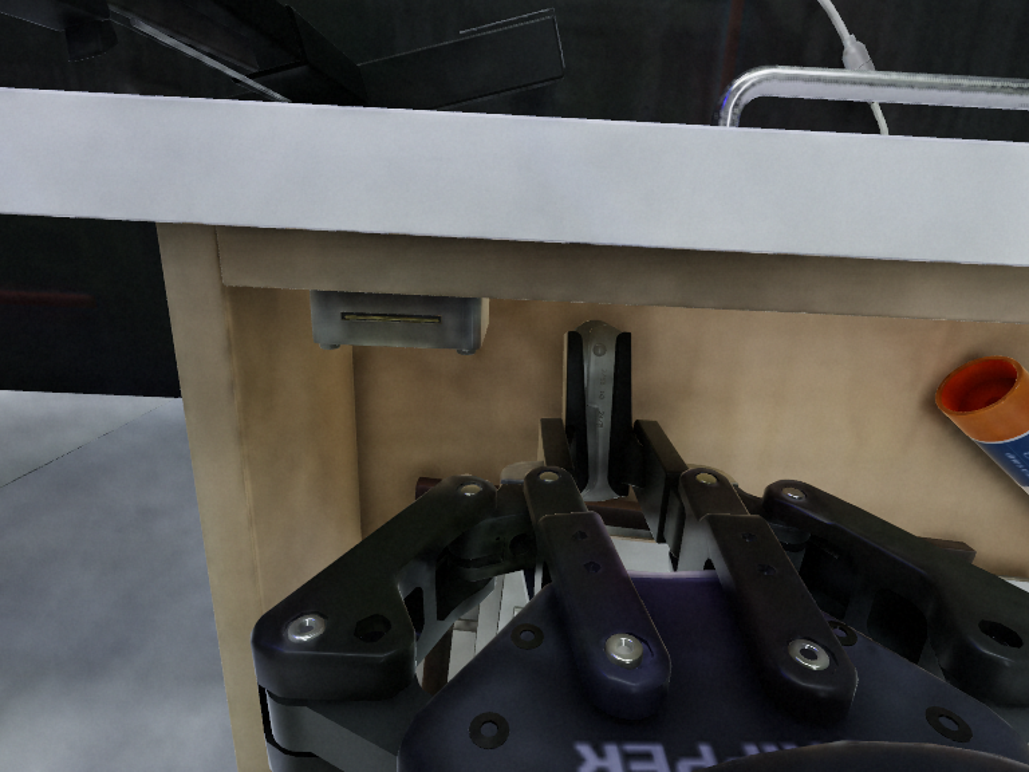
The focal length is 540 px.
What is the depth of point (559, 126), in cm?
8.3
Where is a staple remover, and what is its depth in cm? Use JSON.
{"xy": [591, 410], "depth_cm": 17.0}
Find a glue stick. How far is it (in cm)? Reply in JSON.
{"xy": [998, 420], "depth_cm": 18.2}
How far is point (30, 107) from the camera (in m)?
0.083
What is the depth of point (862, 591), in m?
0.109
